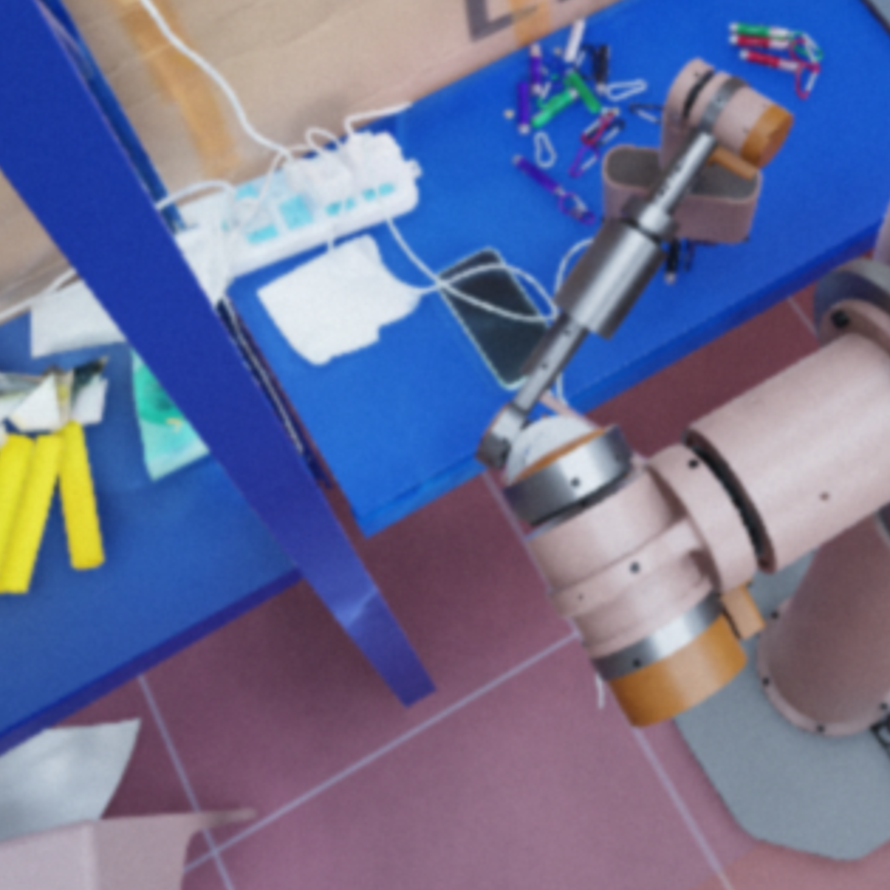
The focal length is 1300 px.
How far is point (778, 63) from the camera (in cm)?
146.0
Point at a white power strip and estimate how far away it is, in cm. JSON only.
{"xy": [272, 244], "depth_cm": 134.7}
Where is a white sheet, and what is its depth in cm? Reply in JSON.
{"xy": [326, 309], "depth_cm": 134.1}
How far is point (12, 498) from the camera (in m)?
1.217
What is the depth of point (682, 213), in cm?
122.6
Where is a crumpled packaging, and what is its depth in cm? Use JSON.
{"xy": [77, 385], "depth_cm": 129.6}
